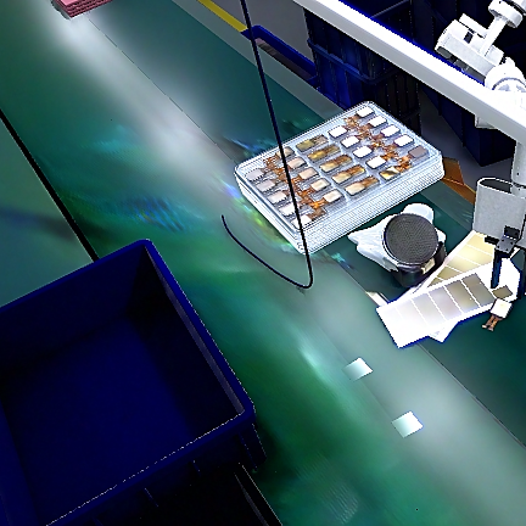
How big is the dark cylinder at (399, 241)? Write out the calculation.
Real size ≈ 15.1 cm
Edges: (387, 217), (420, 283)
Size in the image = √((420 - 387)² + (283 - 217)²) = 74 px
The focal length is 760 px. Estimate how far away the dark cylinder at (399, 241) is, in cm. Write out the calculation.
Distance from the camera = focal length × real size / size in the image = 760 × 15.1 / 74 = 155.1 cm
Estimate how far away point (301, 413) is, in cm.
133.6
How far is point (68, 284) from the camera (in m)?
1.441
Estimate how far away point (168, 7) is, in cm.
248.7
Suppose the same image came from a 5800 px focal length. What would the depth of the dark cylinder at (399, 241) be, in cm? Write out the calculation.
Distance from the camera = focal length × real size / size in the image = 5800 × 15.1 / 74 = 1183.5 cm
